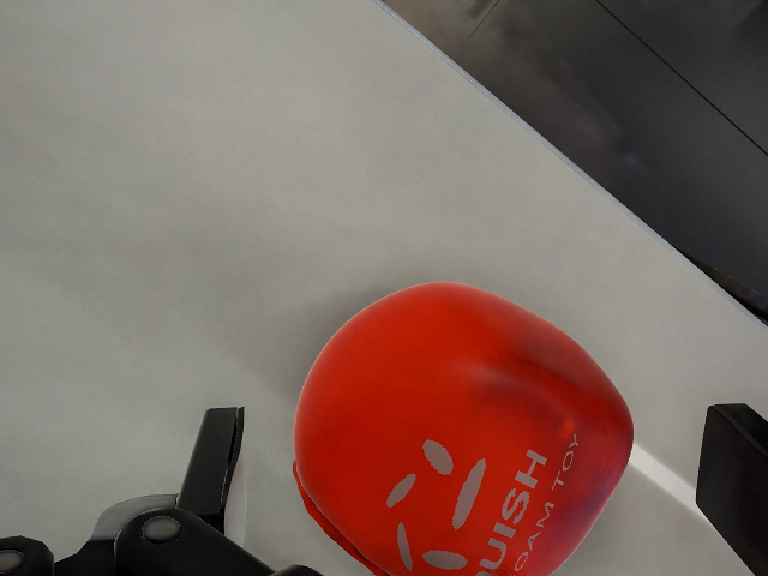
(1) You're looking through the wrist camera. How would you move to aim straight at the spot at (167, 323)?
A: right: 61mm; up: 16mm
B: left: 61mm; up: 16mm
Solution: B
(2) Does the ray from the fingers go within 40mm of the spot at (133, 24)?
A: No
B: Yes
Solution: A
(3) pointing at the spot at (149, 463): required horizontal and vertical move
A: left: 67mm; down: 17mm
B: right: 67mm; down: 17mm
Solution: A
(4) Ignoring left-right and up-down, how far ahead of the fingers along the gripper's pointing direction is the spot at (149, 463) (millimeters)?
Solution: 18mm
